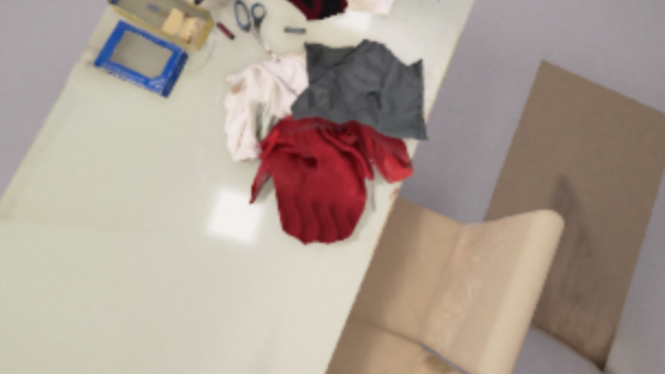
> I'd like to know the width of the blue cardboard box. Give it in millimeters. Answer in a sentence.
From the image, the width of the blue cardboard box is estimated at 143 mm.
